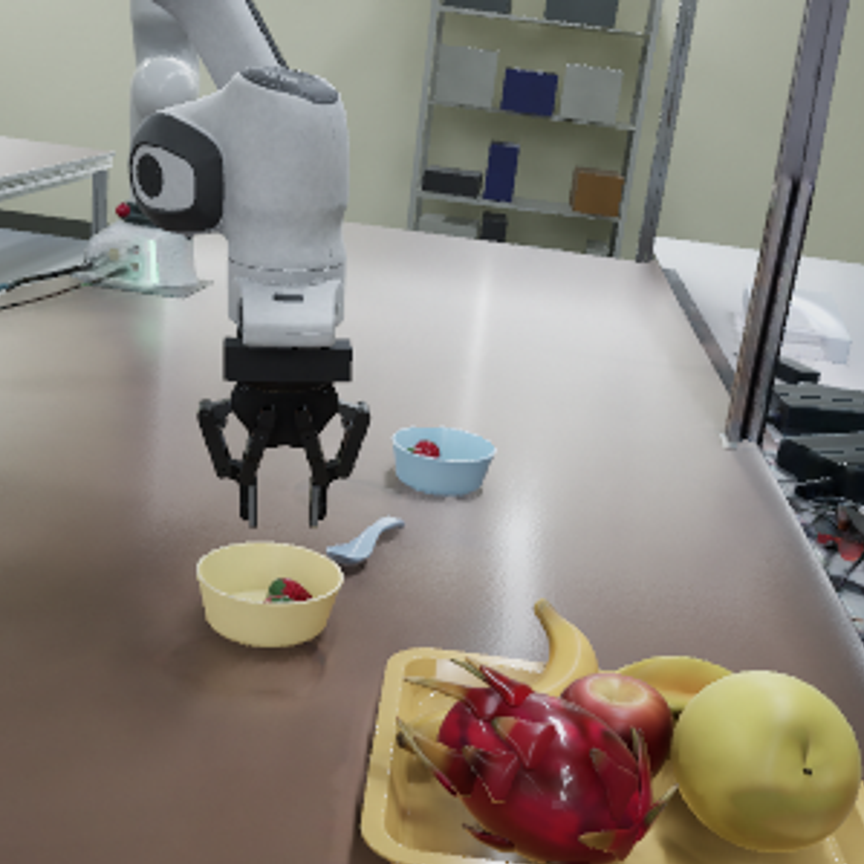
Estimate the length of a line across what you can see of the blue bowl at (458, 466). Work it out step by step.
Physical size: about 10.5 cm
Edge pixels: (395, 462), (491, 462)
Size in the image = 491 - 395 = 96 px
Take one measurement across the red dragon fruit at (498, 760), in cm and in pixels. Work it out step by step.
Physical size: about 17.8 cm
Edge pixels: (396, 717), (652, 825)
Size in the image = sqrt((652 - 396)^2 + (825 - 717)^2) = 278 px
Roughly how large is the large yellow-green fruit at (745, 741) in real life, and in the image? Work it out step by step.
Physical size: about 11.4 cm
Edge pixels: (698, 693), (834, 830)
Size in the image = sqrt((834 - 698)^2 + (830 - 693)^2) = 193 px
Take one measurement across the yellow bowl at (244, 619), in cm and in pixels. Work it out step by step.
Physical size: about 10.4 cm
Edge pixels: (202, 595), (335, 595)
Size in the image = 335 - 202 = 133 px
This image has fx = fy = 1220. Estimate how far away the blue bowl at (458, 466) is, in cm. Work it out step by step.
Depth = focal length * physical size / size in the image = 1220 * 10.5 / 96 = 133.4 cm
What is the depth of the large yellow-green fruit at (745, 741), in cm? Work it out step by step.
Depth = focal length * physical size / size in the image = 1220 * 11.4 / 193 = 72.1 cm
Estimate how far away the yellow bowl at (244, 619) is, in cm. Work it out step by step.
Depth = focal length * physical size / size in the image = 1220 * 10.4 / 133 = 95.4 cm
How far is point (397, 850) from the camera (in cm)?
69.7
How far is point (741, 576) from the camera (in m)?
1.230
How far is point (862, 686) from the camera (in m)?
1.014
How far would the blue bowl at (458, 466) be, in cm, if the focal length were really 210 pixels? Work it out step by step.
Depth = focal length * physical size / size in the image = 210 * 10.5 / 96 = 23.0 cm
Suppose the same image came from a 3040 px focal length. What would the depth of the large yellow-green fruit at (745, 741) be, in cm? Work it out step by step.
Depth = focal length * physical size / size in the image = 3040 * 11.4 / 193 = 179.6 cm
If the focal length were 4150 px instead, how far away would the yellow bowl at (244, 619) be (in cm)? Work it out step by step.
Depth = focal length * physical size / size in the image = 4150 * 10.4 / 133 = 324.5 cm
